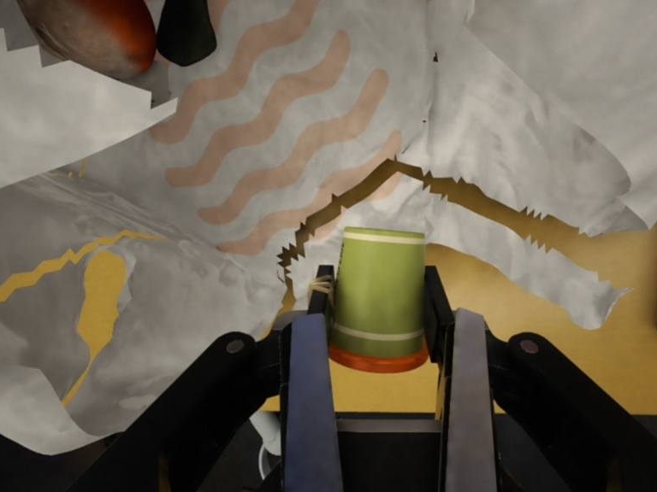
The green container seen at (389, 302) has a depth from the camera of 0.117 metres.
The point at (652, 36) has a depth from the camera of 0.090 metres.
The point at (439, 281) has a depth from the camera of 0.123 metres.
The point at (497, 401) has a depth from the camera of 0.098 metres.
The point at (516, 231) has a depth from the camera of 0.233 metres.
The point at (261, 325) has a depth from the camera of 0.283 metres.
